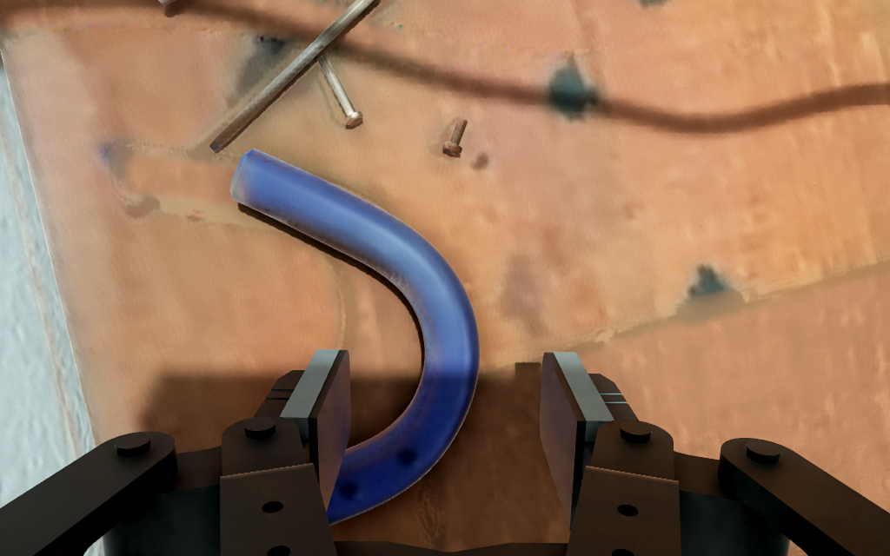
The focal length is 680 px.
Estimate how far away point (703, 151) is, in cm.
18.1
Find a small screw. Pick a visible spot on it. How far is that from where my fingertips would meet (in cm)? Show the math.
Where the fingertips would meet: pixel (446, 398), depth ≈ 15.3 cm
Small screw: pixel (326, 65), depth ≈ 17.6 cm
Ahead = object depth − fingertip depth = 17.6 − 15.3 = 2.3 cm
Right of the fingertips ≈ -3.1 cm
Down from the fingertips ≈ -8.2 cm
Distance = √(ahead² + right² + down²) = √(2.3² + (-3.1)² + (-8.2)²) = 9.1 cm
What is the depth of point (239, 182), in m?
0.166
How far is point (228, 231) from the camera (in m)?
0.181
